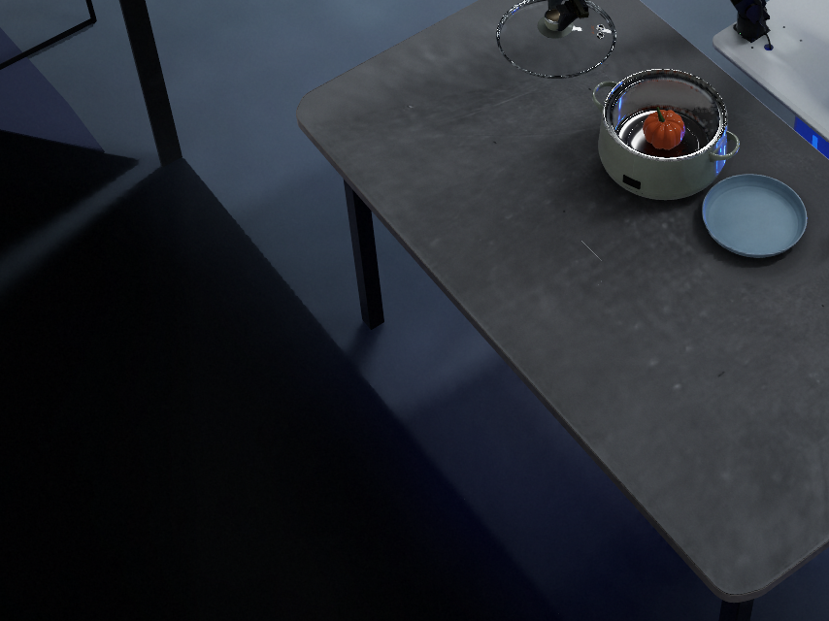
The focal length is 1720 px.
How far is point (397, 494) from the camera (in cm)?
377.8
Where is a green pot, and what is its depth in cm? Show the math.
Position in the image: (633, 100)
Edge pixels: (599, 152), (728, 116)
Size in the image = sqrt((728 - 599)^2 + (152 - 116)^2) = 134 px
Real size: about 25.6 cm
Depth = focal length * real size / size in the image = 1720 * 25.6 / 134 = 328.6 cm
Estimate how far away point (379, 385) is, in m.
3.973
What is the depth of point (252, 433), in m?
3.907
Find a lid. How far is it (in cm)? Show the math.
Position in the image: (583, 49)
Edge pixels: (496, 31), (615, 43)
Size in the image = sqrt((615 - 496)^2 + (43 - 31)^2) = 120 px
Real size: about 23.8 cm
Depth = focal length * real size / size in the image = 1720 * 23.8 / 120 = 341.1 cm
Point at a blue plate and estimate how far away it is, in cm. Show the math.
Position in the image: (755, 220)
Edge pixels: (702, 215), (806, 215)
Size in the image = 806 - 702 = 104 px
Real size: about 19.6 cm
Depth = focal length * real size / size in the image = 1720 * 19.6 / 104 = 324.2 cm
